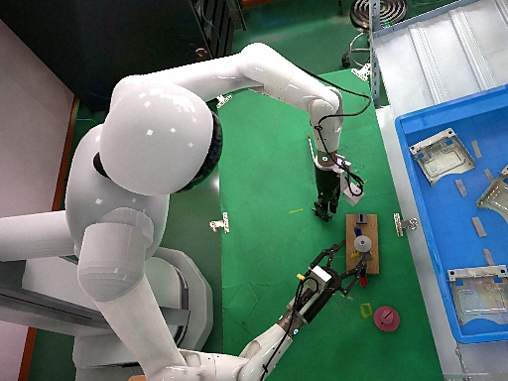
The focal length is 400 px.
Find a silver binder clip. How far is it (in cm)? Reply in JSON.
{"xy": [408, 226], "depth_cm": 125.5}
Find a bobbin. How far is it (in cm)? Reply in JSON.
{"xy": [386, 317], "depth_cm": 107.6}
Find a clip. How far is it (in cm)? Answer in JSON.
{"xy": [224, 220], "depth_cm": 138.0}
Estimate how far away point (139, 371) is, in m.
1.89
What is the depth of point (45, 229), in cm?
110.3
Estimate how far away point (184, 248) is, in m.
2.28
